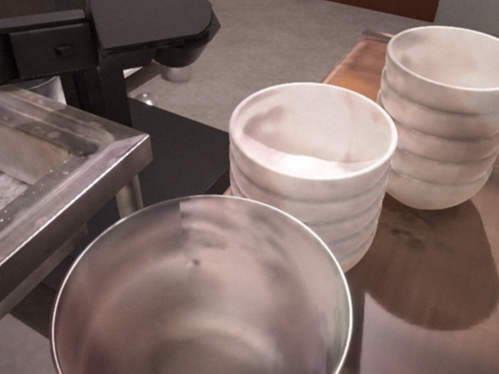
the white bowl located at column 332, row 142, width
Roughly is fine. Use a full sentence.
Answer: A gripper closing on the white bowl located at column 332, row 142 needs an opening of about 11 cm.
In this picture, how far from the camera is the white bowl located at column 332, row 142? Roughly is fine. Use a full sentence.
Answer: The white bowl located at column 332, row 142 lies at roughly 40 cm from the camera.
